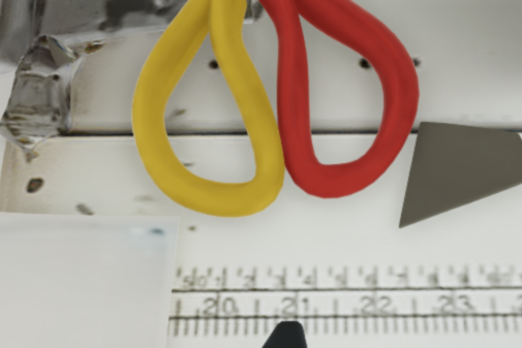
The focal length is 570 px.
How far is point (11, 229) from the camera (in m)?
0.188
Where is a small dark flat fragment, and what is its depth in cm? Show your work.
Position in the image: (492, 160)
Edge pixels: (408, 176), (519, 135)
Apparent size = sqrt((519 - 408)**2 + (176 - 135)**2) = 118 px
Real size ~ 4.3 cm
Depth = focal length * real size / apparent size = 570 * 4.3 / 118 = 20.8 cm
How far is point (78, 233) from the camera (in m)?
0.192
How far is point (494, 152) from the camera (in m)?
0.201
